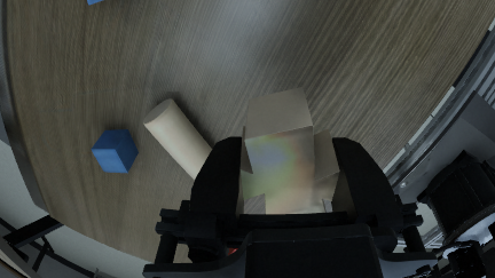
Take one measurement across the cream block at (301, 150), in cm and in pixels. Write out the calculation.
Actual size ~ 4.1 cm
Edges: (241, 150), (334, 150)
Size in the image = 334 - 241 = 93 px
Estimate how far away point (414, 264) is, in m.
0.062
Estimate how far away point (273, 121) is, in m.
0.095
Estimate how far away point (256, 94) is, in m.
0.197
